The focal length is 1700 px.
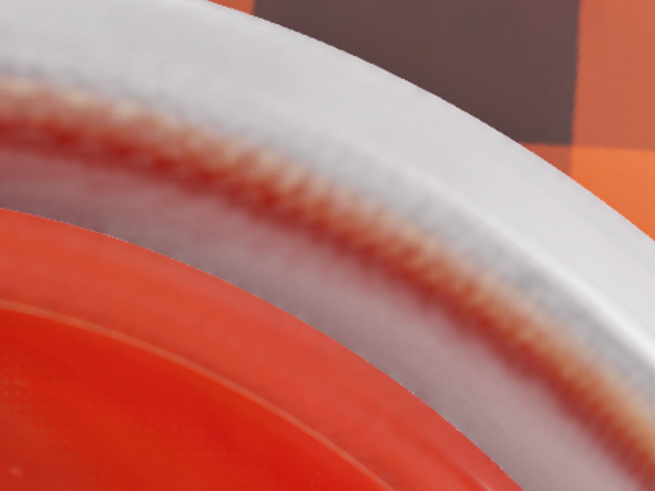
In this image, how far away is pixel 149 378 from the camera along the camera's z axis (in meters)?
0.145

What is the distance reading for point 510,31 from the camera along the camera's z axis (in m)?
0.212

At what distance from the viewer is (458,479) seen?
127 millimetres

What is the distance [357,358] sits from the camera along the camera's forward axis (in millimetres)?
130

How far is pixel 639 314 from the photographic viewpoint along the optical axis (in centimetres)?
12.2

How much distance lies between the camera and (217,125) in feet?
0.429

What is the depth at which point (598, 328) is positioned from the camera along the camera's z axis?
0.122m

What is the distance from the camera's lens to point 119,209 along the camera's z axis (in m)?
0.144

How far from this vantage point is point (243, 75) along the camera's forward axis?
0.429 ft
